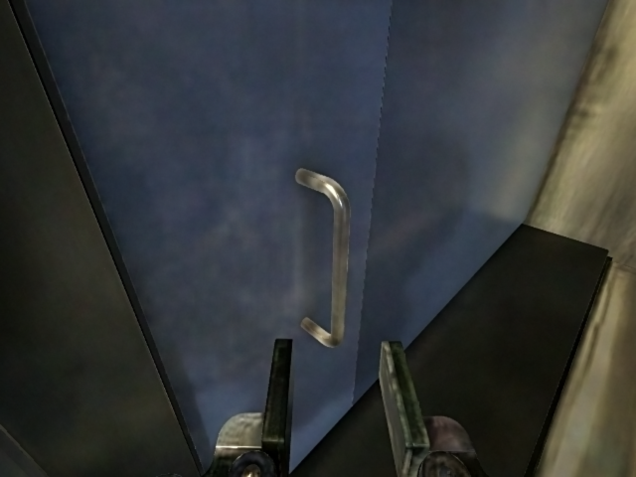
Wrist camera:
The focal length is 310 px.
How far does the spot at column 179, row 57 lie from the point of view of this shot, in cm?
approximately 10.0 centimetres
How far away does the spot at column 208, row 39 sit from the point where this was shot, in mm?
approximately 104 millimetres
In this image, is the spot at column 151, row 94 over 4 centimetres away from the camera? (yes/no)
yes
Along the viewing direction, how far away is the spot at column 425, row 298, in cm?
approximately 38.8 centimetres
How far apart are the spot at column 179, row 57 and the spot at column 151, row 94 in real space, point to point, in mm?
approximately 15 millimetres
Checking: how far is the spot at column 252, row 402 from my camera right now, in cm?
approximately 20.0 centimetres
